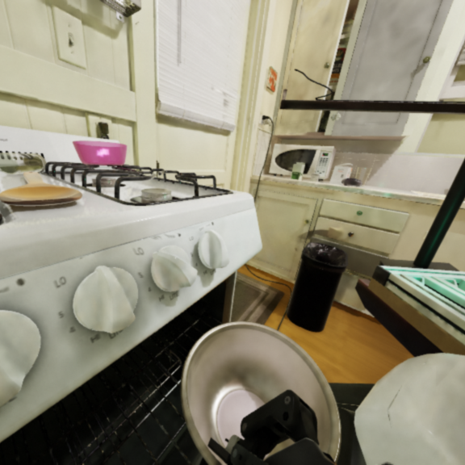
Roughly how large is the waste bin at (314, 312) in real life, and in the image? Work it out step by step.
True span ≈ 59.5 cm
Opposite edges: (299, 326), (329, 245)
Span in pixels = √((329 - 299)² + (326 - 245)²) = 86 px
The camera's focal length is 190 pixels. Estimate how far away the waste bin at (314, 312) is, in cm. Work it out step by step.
Depth = focal length × true span / span in pixels = 190 × 59.5 / 86 = 131.5 cm
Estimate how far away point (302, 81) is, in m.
1.43
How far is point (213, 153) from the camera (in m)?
1.37
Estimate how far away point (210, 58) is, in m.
1.07
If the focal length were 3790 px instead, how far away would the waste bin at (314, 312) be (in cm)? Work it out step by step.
Depth = focal length × true span / span in pixels = 3790 × 59.5 / 86 = 2622.2 cm
